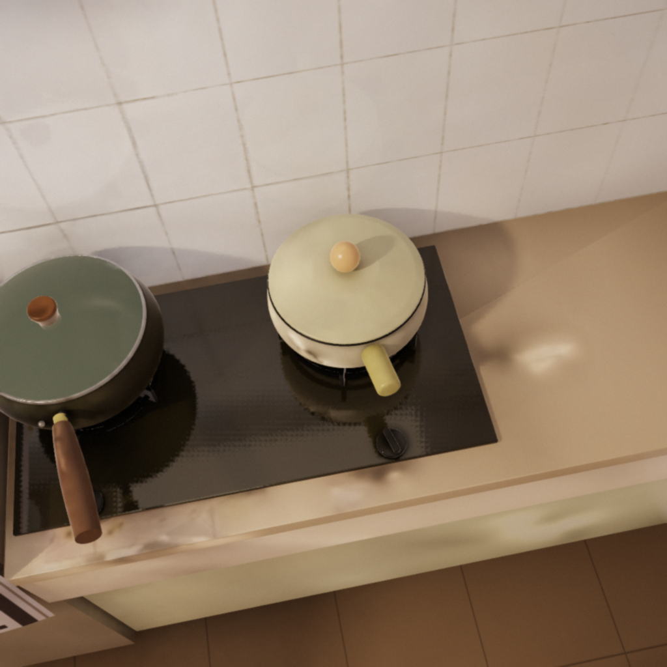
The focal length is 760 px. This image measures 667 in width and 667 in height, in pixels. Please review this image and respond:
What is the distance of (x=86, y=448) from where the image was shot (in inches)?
46.65

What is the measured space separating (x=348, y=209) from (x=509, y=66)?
0.342 meters

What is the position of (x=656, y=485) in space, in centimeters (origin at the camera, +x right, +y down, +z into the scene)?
(64.0, 30.1, 151.0)

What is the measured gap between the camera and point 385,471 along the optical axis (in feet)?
3.774

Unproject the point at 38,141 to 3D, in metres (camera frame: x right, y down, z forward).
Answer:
(-0.400, -0.261, 1.034)

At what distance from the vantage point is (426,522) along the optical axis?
4.150ft

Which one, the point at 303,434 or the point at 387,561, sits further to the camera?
the point at 387,561

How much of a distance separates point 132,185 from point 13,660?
1.122 metres

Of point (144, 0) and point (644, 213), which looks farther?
point (644, 213)

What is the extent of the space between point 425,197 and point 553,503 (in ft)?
2.129

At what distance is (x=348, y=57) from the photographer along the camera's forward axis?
1.018 metres

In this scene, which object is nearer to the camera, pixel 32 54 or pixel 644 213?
pixel 32 54

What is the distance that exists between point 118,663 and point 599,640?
1069 millimetres

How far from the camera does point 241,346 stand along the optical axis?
49.79 inches

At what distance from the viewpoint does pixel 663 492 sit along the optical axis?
1.566 meters

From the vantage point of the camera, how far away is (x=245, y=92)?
3.390 feet

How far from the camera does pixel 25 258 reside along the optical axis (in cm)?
122.4

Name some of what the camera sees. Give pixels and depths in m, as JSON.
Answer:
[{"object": "cream pot", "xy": [383, 368], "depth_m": 1.077}, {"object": "cookware", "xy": [339, 275], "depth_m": 1.124}, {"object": "hob knob", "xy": [385, 440], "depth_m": 1.158}, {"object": "dark cooking pot", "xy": [148, 351], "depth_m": 1.097}, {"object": "pot lid", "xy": [62, 342], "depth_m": 1.054}]
